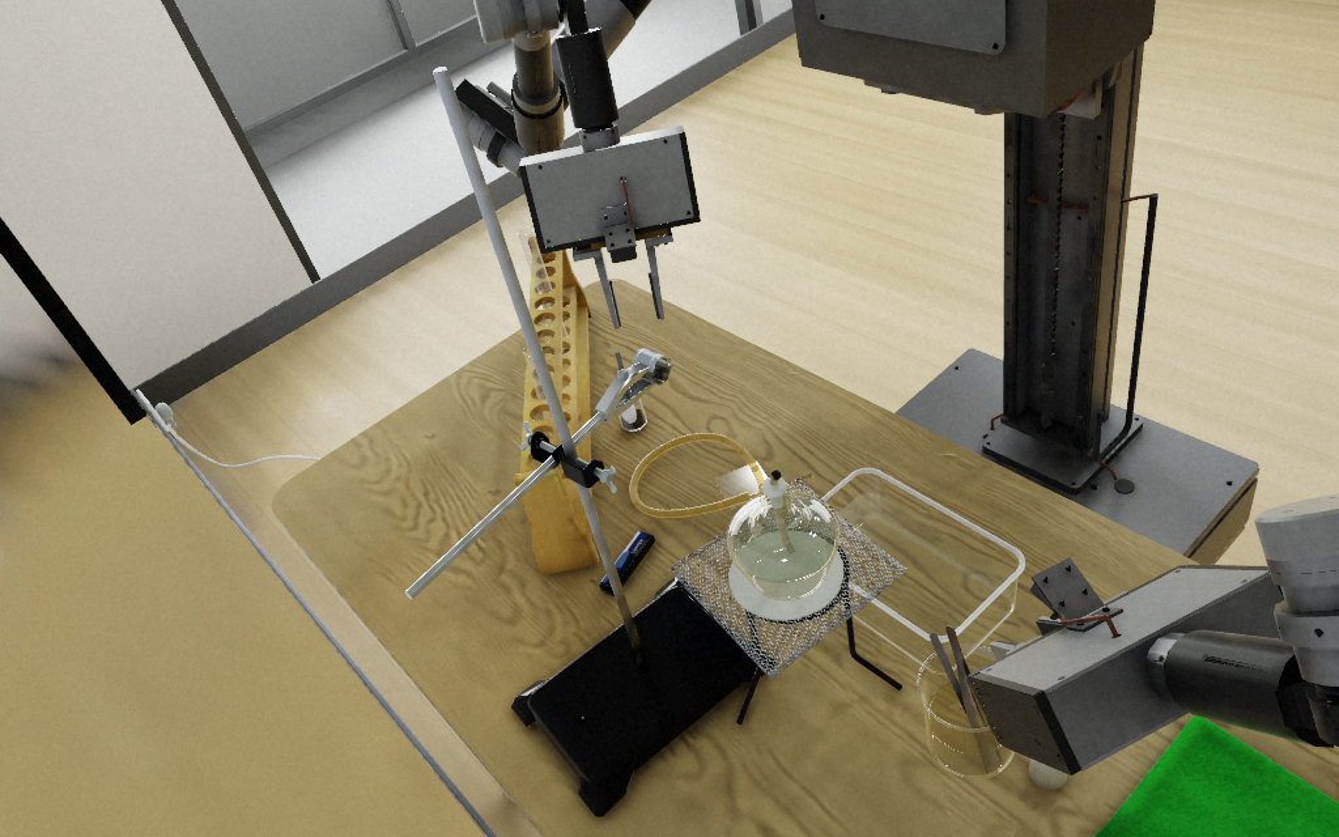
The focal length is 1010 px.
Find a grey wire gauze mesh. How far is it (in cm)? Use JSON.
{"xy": [735, 576], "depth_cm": 86.9}
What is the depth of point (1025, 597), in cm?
95.8
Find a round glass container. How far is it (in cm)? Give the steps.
Pixel: (787, 522)
Edges: (744, 504), (825, 577)
Size in pixels = sqrt((825 - 744)^2 + (577 - 504)^2) = 109 px
Real size: about 9.0 cm
Distance = focal length * real size / size in pixels = 1010 * 9.0 / 109 = 83.4 cm
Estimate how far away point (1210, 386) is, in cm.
212.3
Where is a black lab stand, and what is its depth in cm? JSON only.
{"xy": [645, 666], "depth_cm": 95.2}
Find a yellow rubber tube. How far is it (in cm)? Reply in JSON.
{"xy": [638, 471], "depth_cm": 119.0}
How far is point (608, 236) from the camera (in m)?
0.92
